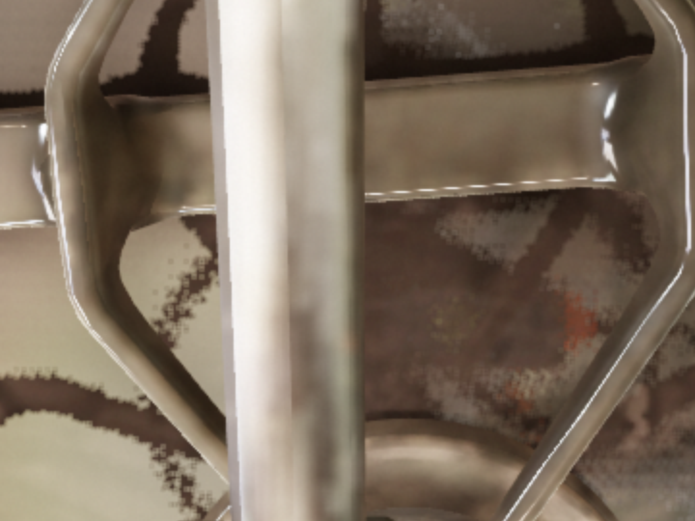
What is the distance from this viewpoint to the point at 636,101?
0.791 ft

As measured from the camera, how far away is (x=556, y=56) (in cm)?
27.5

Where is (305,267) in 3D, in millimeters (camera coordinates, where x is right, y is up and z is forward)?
(-4, -1, 123)

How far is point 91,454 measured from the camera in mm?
296

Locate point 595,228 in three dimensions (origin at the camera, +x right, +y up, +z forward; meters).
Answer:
(0.049, 0.006, 0.282)

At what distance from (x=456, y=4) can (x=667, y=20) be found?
6.3 centimetres

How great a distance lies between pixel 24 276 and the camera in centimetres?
28.8

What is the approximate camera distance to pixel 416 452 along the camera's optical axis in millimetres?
287

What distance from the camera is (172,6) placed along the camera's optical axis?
275mm

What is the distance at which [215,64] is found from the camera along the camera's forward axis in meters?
0.13

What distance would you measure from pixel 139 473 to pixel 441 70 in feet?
0.34

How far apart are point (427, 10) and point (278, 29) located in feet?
0.50

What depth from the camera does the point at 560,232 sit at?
0.28 metres

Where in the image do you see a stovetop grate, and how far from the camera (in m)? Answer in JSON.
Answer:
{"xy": [641, 110], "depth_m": 0.238}
